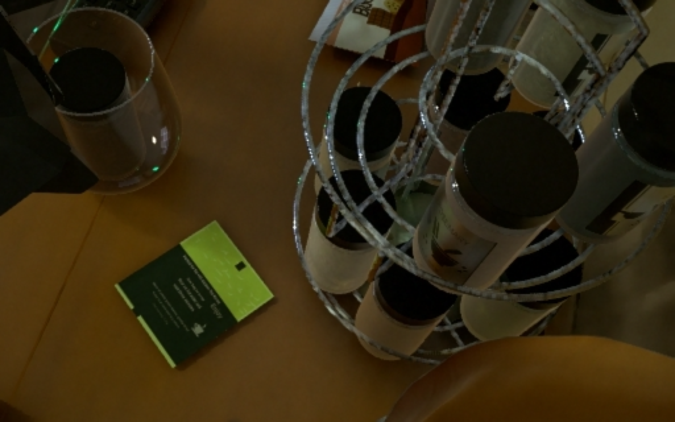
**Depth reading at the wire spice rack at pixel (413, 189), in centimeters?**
Approx. 50.1cm.

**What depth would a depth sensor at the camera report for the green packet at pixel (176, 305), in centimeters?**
Approx. 45.9cm.

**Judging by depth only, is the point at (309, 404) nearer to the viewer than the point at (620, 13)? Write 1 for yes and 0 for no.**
0

